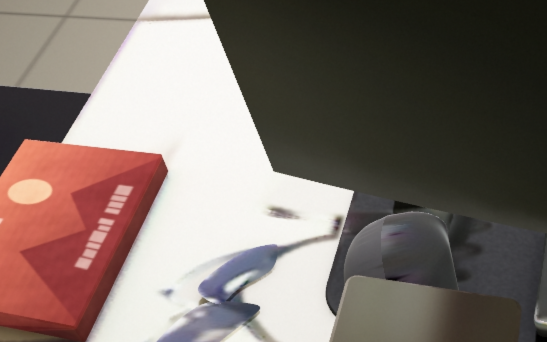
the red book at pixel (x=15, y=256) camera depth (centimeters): 55.2
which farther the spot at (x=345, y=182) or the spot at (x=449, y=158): spot at (x=345, y=182)
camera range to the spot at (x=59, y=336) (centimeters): 52.3
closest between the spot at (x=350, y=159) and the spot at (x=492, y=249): spot at (x=350, y=159)
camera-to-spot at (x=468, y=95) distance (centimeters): 26.5
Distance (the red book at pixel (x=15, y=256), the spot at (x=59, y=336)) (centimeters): 7.0
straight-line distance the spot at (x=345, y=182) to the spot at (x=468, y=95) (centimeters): 15.1
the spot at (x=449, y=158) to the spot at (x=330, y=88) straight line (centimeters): 5.6
